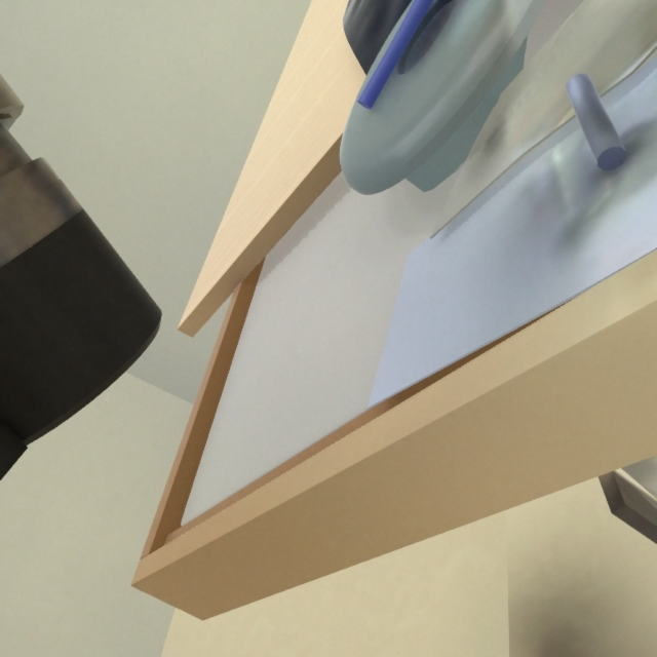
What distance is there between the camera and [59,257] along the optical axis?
0.450ft

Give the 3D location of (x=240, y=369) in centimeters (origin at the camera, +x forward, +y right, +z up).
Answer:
(49.8, -6.7, -3.1)

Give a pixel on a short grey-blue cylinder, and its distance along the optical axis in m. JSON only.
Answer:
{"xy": [601, 134], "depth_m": 0.205}

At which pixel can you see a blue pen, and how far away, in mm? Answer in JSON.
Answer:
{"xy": [417, 10], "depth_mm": 351}

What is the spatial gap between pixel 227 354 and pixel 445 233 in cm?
28.9

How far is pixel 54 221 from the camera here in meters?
0.139

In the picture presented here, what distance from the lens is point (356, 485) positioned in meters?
0.266

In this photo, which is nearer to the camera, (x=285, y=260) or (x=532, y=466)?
(x=532, y=466)

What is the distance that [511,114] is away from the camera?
0.909ft

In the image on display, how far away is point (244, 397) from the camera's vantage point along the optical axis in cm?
45.5

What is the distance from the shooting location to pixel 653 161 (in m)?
0.193

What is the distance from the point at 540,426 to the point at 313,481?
10.3 cm

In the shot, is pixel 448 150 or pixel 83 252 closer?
pixel 83 252

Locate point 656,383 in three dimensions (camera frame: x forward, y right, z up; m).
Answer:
(0.188, 0.095, -0.016)

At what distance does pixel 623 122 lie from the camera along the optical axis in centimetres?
21.5

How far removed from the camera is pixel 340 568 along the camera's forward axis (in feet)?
1.087

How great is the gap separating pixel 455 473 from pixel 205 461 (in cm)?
25.6

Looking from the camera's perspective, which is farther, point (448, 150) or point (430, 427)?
point (448, 150)

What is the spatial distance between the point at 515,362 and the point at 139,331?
0.114 m
